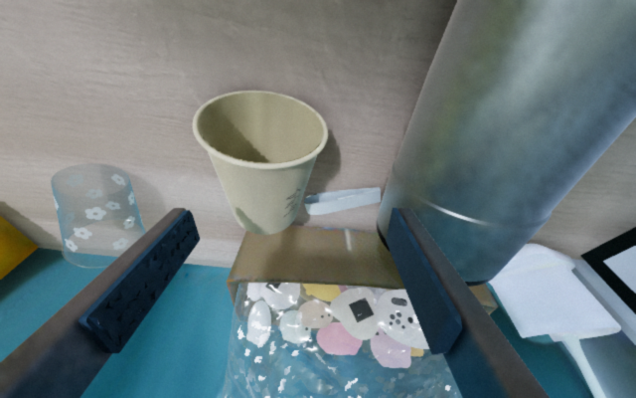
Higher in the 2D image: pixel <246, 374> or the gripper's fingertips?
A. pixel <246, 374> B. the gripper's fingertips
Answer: B
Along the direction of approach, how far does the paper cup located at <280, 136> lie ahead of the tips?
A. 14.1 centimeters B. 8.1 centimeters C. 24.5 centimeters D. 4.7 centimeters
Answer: B
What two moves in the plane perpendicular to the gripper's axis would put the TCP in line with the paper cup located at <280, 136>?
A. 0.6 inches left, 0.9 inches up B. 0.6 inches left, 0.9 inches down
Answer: A
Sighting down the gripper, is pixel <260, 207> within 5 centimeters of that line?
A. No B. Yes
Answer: B
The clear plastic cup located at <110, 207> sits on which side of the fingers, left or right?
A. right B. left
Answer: B
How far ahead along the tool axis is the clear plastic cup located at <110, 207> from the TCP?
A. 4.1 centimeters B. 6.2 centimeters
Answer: B
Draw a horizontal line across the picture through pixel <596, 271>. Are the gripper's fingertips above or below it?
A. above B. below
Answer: A
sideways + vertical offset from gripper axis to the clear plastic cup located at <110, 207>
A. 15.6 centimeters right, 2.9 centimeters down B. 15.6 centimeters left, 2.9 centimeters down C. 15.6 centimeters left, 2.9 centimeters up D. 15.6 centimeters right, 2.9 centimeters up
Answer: B
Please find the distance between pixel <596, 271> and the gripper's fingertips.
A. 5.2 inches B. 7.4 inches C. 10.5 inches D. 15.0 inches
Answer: D
